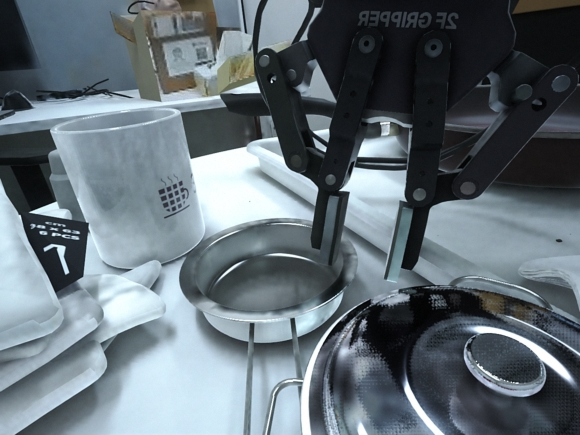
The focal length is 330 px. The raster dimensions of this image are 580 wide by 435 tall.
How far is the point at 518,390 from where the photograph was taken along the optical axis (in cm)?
7.4

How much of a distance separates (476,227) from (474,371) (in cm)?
19.7

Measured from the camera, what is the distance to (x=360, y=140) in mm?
164

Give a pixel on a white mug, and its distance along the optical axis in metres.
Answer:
(150, 185), 0.217 metres

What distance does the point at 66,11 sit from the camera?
1436 mm

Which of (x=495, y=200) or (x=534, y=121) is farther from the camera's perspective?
(x=495, y=200)

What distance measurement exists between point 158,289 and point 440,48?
202 millimetres

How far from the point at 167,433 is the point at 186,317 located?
0.066m

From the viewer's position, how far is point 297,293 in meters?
0.201

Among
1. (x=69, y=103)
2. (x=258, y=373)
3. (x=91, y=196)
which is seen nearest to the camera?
(x=258, y=373)

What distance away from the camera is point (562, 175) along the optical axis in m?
0.275

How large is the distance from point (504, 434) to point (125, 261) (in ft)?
0.751

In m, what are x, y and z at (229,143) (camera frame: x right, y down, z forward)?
(-0.344, -0.425, 1.913)

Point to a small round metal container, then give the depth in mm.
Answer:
(244, 278), 218 mm

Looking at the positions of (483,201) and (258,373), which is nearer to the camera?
(258,373)

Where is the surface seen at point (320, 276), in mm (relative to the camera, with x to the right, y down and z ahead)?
(19, 38, 214)

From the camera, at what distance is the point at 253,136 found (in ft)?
6.374

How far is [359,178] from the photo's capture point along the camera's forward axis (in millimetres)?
360

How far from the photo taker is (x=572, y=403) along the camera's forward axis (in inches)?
3.11
